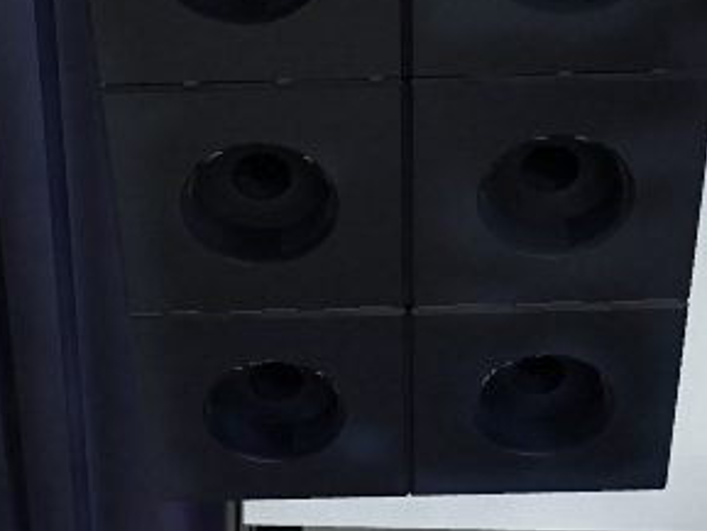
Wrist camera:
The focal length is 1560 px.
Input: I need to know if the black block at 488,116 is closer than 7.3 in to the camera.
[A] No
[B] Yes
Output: B
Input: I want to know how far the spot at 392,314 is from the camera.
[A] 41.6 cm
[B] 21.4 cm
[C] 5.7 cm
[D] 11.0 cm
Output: D
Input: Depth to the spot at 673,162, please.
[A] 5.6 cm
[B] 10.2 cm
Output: B
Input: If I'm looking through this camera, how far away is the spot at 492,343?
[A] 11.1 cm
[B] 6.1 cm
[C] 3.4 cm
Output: A
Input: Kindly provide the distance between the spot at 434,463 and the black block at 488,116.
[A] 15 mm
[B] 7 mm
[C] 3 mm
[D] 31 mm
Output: D
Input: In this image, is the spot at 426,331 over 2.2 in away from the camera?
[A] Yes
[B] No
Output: A
